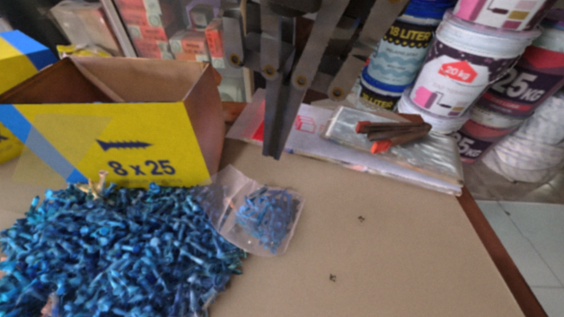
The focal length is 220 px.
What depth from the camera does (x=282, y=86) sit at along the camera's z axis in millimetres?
123

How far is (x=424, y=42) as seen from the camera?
102.8 cm

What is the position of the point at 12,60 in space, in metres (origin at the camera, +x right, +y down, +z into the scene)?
(-0.276, -0.100, 0.223)

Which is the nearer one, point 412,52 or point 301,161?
point 301,161

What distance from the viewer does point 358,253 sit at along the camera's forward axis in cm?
19.8

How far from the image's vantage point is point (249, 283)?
0.179 m

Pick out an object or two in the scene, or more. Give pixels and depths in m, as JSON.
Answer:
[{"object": "dark brown rods", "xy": [374, 131], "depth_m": 0.268}, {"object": "open yellow box", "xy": [168, 109], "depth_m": 0.164}]

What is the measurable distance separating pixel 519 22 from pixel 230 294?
1.144m

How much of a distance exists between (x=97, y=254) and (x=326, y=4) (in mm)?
245

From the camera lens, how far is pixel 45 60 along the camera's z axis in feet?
0.792

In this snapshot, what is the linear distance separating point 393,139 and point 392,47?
1.069 m

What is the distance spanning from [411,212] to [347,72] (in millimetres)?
193

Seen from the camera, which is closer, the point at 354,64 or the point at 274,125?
the point at 354,64

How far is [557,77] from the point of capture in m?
0.888

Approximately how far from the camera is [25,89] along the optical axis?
7.15 inches

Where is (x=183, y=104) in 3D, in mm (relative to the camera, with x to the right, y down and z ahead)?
(-73, -40, 162)

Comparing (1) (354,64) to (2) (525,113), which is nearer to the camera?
(1) (354,64)

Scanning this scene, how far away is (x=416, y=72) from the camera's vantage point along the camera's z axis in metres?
1.166
